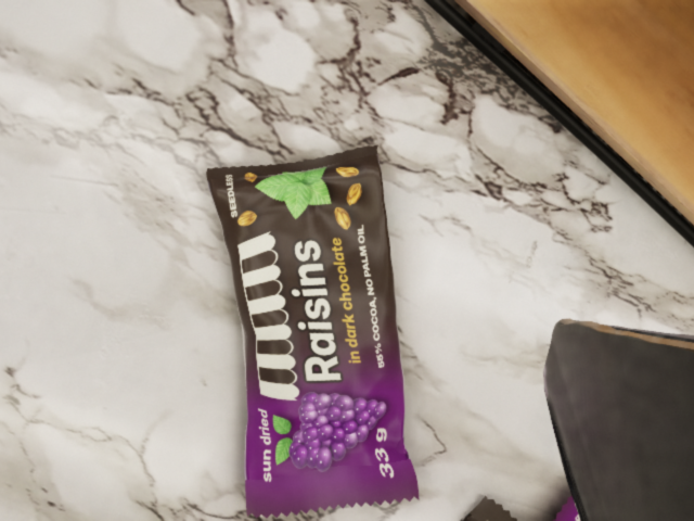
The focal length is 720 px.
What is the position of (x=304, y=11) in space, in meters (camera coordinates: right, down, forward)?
(-0.015, -0.089, 0.258)

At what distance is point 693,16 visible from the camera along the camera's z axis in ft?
0.842

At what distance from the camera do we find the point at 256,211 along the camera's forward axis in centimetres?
24.4

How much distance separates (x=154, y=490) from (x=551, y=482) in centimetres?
14.8

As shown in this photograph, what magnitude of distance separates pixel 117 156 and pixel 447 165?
0.119m

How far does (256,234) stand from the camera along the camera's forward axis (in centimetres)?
24.6

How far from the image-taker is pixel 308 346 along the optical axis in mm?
246

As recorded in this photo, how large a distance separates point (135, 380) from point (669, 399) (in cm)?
22.2

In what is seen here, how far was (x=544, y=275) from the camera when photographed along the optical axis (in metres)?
0.272

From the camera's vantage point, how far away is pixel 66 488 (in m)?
0.254

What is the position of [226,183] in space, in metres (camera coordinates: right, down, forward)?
(-0.041, -0.026, 0.242)

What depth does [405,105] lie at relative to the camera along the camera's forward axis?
263 mm

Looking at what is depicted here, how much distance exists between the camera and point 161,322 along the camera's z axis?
0.256m

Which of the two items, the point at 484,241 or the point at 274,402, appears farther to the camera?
the point at 484,241

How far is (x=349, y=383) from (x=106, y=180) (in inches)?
4.37

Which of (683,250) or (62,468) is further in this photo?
(683,250)
